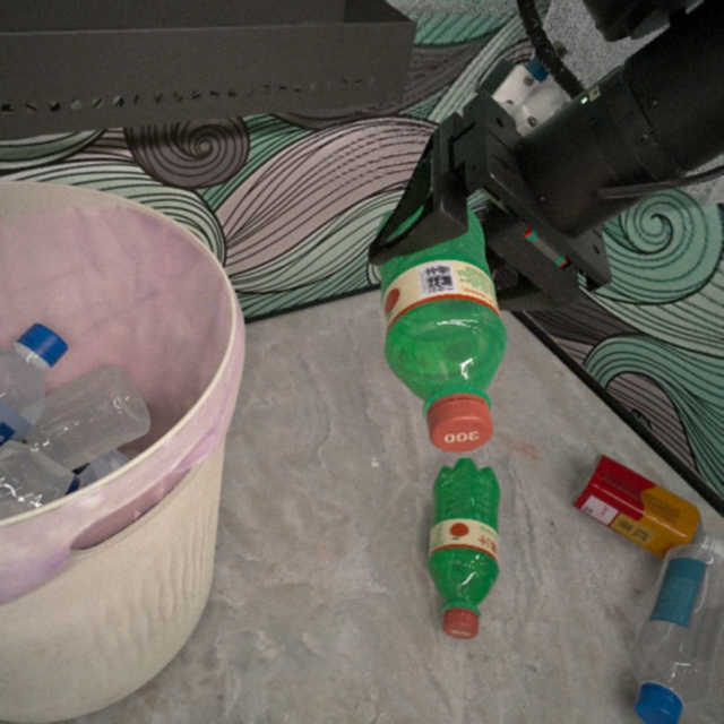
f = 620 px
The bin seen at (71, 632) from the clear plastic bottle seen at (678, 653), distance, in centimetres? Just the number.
44.4
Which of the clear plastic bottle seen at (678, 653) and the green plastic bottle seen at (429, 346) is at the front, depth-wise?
green plastic bottle
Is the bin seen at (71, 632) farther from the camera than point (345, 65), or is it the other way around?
point (345, 65)
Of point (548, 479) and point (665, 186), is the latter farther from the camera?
No.
